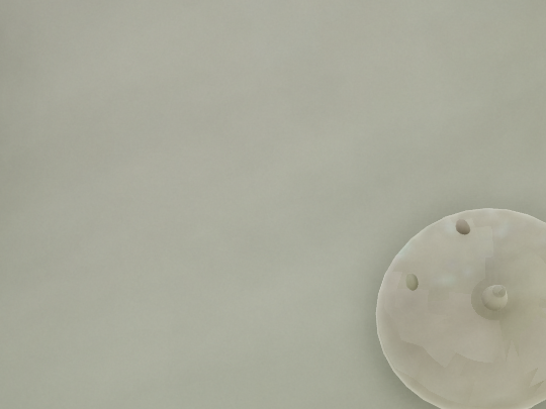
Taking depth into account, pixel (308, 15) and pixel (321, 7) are four millimetres apart.
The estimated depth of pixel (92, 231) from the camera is three hundred millimetres.
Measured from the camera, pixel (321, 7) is three hundred nine millimetres away.
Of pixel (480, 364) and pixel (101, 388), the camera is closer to pixel (480, 364).
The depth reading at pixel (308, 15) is three hundred eight millimetres.
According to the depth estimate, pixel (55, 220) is three hundred two millimetres from the camera.
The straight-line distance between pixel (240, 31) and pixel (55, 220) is seventy-four millimetres.
